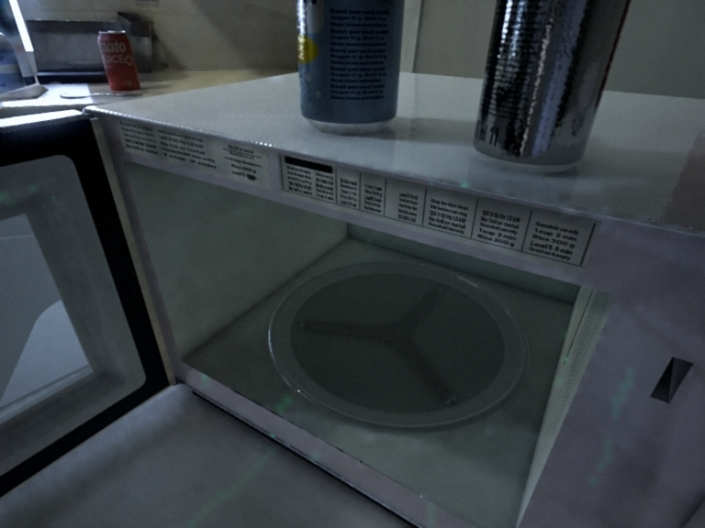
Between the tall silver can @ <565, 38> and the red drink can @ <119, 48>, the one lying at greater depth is the red drink can.
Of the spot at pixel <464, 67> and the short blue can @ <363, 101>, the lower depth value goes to the short blue can @ <363, 101>.
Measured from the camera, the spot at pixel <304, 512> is 36.6 centimeters away.
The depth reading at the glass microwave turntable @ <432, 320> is 51.6 centimeters.
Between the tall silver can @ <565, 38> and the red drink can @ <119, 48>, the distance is 105.7 centimeters.
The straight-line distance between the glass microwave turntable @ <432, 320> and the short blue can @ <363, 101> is 32.6 centimeters.
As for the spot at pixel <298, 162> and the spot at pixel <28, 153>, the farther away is the spot at pixel <28, 153>.
